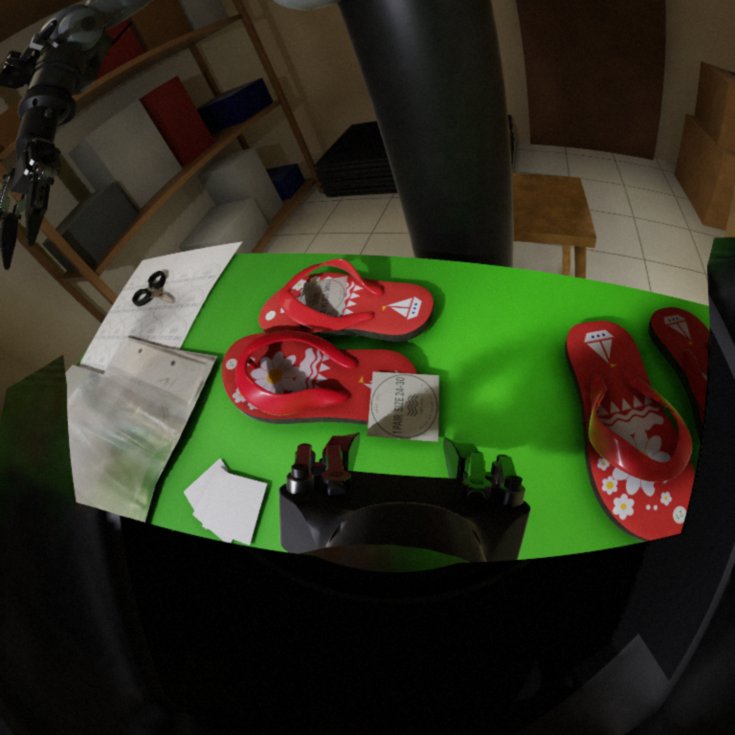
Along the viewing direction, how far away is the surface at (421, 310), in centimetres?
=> About 29.5 cm
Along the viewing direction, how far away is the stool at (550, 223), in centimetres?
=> About 75.9 cm
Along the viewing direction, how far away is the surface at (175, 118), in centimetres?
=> About 107.6 cm
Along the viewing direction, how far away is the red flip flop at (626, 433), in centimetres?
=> About 19.3 cm
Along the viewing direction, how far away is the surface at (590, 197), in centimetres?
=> About 137.7 cm
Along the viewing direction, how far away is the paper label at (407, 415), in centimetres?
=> About 24.9 cm
